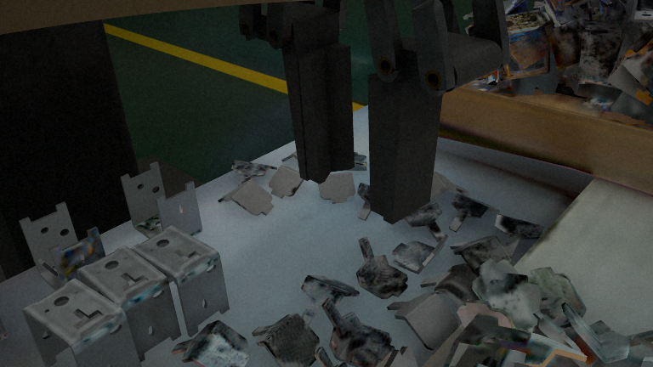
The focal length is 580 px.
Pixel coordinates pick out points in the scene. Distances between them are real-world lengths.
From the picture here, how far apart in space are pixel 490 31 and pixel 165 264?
15.0cm

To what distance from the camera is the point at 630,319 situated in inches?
8.34

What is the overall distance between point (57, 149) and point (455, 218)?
1.349ft

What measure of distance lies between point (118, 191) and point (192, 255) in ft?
1.338

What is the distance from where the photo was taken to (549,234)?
259mm

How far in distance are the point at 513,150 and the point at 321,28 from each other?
5.95 inches

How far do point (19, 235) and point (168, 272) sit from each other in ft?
1.316

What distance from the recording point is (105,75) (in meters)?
0.561

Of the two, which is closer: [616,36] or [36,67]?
[616,36]

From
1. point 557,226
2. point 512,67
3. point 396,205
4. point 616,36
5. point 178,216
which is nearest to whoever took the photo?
point 396,205

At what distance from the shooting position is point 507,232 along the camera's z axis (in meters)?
0.282

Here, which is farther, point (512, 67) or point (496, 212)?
point (512, 67)

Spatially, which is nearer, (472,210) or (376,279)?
(376,279)

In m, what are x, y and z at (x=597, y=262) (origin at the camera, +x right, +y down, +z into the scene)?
(0.111, 0.033, 0.240)

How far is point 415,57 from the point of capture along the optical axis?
18.1 centimetres

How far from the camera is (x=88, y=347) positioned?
20.4 centimetres

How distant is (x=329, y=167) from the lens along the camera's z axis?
256 mm

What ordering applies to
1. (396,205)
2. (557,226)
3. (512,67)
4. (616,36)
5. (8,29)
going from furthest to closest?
(512,67) → (616,36) → (557,226) → (396,205) → (8,29)

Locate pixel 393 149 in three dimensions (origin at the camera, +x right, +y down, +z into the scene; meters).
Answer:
(0.023, -0.012, 0.205)

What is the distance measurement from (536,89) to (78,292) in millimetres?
328

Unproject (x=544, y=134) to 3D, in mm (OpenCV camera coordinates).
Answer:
(115, -26, 308)

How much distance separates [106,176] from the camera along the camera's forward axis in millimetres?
598

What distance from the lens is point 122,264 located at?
9.26 inches
